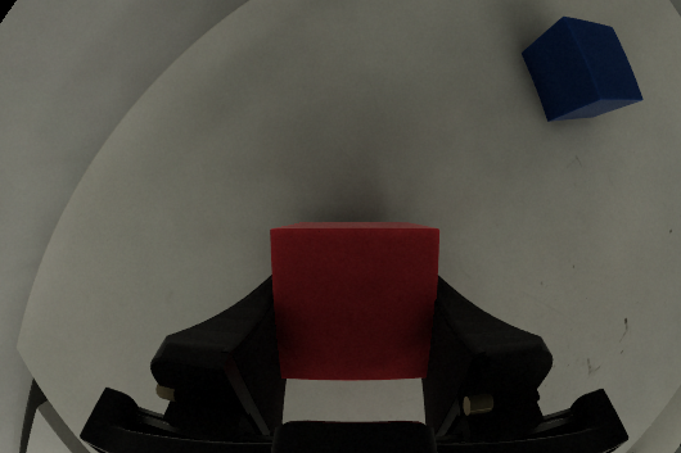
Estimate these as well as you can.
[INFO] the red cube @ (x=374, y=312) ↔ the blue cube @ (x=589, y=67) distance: 15.8 cm
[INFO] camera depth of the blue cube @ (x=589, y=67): 9.0 cm
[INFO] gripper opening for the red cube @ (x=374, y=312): 4.9 cm
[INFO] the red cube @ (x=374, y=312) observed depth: 8.6 cm
